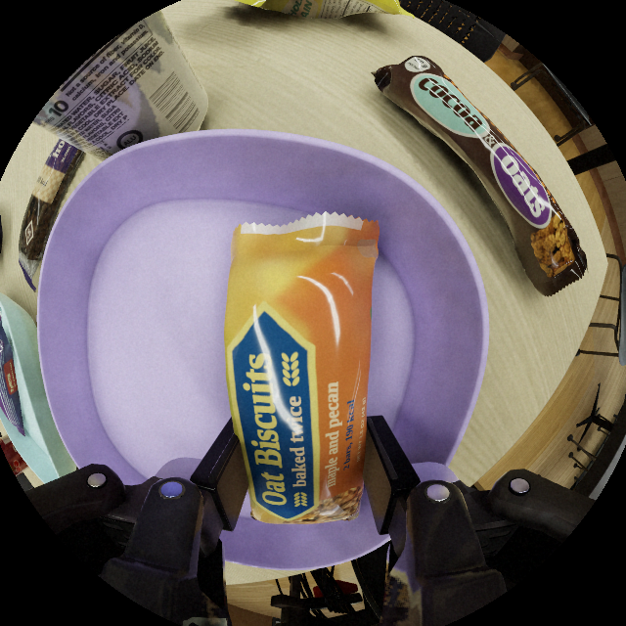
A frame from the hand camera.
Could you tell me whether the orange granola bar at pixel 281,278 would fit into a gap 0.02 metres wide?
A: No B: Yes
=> A
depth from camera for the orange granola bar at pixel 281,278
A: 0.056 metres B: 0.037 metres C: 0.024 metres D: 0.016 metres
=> A
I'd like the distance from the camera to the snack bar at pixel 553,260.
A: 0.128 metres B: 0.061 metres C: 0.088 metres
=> B
